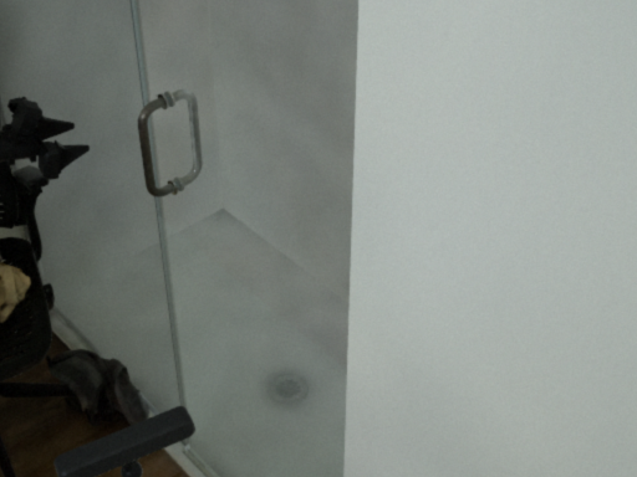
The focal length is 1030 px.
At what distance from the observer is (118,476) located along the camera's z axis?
2.669 m

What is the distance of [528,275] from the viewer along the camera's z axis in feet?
3.616

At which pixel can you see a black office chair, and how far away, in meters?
(20, 210), 2.527 meters

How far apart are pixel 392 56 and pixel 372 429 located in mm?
622

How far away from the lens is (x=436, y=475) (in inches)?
56.39

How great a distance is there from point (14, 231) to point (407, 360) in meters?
1.880

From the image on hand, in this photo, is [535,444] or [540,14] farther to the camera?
[535,444]

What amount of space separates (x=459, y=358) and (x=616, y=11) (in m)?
0.523

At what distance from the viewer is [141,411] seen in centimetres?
271.0

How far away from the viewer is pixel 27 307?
2459 mm

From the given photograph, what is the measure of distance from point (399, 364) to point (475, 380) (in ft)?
0.472

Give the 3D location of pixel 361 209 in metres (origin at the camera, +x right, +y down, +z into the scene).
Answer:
(0.053, -0.036, 1.288)

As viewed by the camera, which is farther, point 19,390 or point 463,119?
point 19,390

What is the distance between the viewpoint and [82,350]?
2841 millimetres

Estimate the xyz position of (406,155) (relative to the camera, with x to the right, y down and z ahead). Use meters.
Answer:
(0.099, -0.093, 1.172)

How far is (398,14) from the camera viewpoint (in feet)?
3.535

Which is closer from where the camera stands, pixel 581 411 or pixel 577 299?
pixel 577 299

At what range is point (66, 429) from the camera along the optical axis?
2.786 metres
